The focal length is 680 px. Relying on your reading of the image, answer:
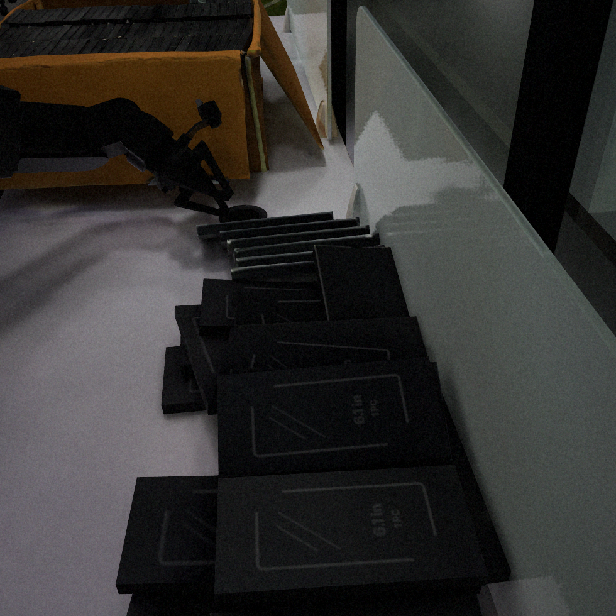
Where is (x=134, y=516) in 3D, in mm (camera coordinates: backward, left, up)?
(-522, 134, -161)

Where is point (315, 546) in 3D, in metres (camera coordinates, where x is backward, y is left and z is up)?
(-0.472, -0.005, -0.166)

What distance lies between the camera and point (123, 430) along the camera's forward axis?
69.3cm

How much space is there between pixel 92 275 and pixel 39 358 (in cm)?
17.0

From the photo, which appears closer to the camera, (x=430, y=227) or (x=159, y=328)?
(x=430, y=227)

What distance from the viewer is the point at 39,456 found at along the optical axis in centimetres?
66.7

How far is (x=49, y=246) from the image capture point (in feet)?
3.215

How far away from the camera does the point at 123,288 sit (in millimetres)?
892

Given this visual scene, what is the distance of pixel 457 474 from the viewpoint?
51.9cm

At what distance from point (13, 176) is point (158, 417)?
535mm

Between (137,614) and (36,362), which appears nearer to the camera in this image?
(137,614)

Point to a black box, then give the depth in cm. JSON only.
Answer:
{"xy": [348, 516], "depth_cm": 49.0}

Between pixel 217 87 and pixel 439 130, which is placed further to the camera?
pixel 217 87

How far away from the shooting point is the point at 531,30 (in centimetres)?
47.1

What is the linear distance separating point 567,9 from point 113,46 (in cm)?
83.5

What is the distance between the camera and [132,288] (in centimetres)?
89.1

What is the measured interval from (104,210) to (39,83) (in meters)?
0.204

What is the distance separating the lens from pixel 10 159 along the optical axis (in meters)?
0.791
